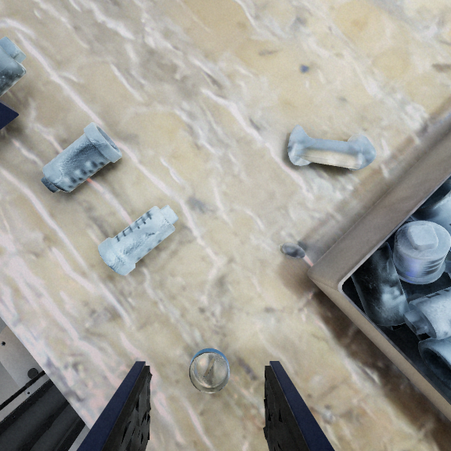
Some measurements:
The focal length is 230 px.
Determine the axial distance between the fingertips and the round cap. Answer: It's 2.0 cm.
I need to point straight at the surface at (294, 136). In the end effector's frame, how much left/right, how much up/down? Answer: Go 3.8 cm right and 10.3 cm up.
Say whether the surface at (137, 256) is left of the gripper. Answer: Yes
